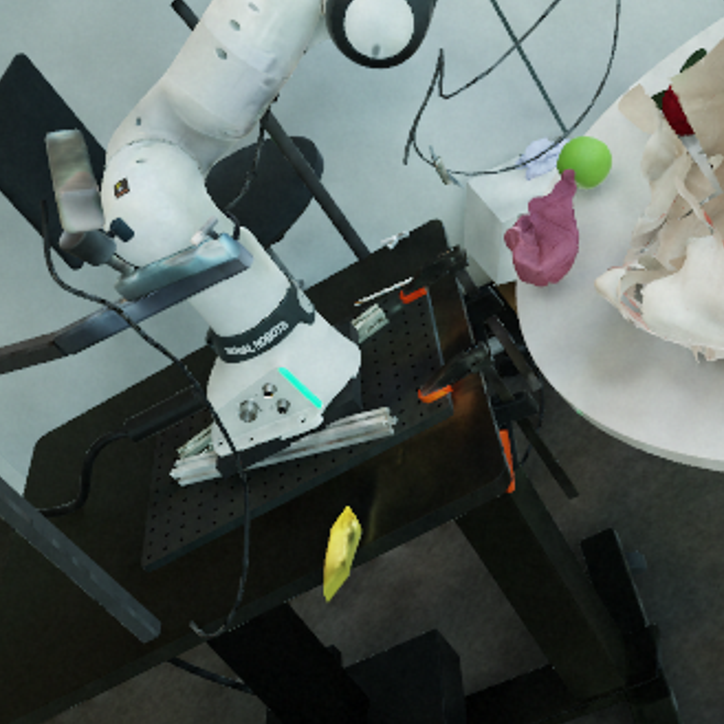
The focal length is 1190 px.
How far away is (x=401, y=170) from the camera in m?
2.852

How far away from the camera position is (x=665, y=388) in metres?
1.308

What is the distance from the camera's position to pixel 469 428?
138.7cm

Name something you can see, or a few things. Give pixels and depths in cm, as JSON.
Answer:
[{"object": "cream bag", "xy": [692, 260], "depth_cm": 115.4}, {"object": "green toy fruit", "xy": [584, 152], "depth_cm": 163.2}]

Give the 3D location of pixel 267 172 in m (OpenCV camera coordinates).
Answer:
(-0.188, -0.380, 2.421)

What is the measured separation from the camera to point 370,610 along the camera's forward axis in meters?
2.435

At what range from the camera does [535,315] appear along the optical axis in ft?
5.051

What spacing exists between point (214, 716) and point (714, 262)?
1.703 meters

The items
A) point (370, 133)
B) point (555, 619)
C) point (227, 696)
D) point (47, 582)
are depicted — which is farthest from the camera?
point (370, 133)

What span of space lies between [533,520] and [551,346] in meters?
0.323

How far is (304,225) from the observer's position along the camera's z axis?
2962mm

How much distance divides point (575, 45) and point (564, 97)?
0.128m

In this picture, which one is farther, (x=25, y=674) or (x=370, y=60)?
(x=25, y=674)

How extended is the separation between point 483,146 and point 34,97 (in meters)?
1.003

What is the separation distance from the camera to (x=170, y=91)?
1293mm

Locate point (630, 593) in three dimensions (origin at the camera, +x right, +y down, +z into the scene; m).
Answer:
(0.458, 0.395, 2.008)

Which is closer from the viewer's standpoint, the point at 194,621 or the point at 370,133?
the point at 194,621

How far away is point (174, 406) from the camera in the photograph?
1.551 metres
